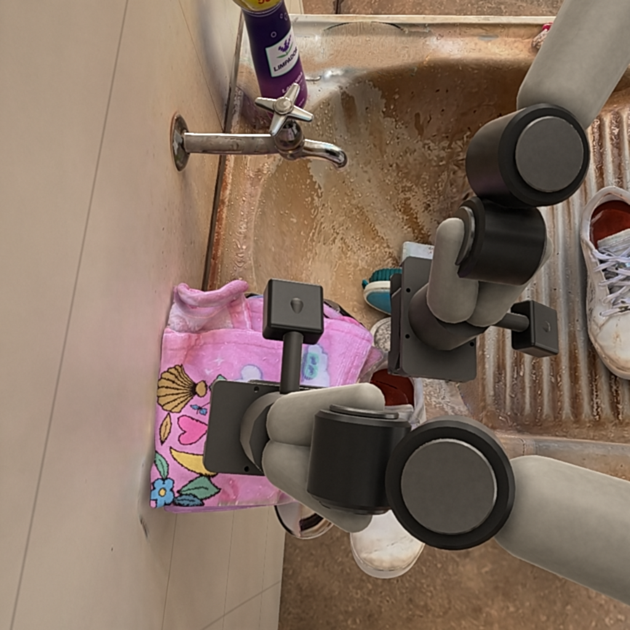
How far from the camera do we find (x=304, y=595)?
57.89 inches

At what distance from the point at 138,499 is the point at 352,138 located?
0.573 meters

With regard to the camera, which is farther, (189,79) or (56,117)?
(189,79)

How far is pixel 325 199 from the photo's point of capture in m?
0.942

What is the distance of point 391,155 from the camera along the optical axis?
961 mm

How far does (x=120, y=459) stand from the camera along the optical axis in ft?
1.680

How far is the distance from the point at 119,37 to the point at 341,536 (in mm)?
1258

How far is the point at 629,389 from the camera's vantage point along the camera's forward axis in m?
0.741

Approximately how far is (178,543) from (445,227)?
445mm

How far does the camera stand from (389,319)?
0.959 meters

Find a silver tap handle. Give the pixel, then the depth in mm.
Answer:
[280,105], 558 mm

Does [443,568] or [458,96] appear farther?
[443,568]

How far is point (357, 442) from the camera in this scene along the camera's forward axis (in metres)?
0.369

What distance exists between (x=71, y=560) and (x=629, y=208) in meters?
0.693

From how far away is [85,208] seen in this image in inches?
16.77

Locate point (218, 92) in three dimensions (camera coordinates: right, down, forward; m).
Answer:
(-0.111, -0.255, 0.769)

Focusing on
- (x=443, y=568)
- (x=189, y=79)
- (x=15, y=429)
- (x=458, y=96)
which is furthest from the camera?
(x=443, y=568)

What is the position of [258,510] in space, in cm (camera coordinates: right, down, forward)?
(-10.0, 34.8, 119.0)
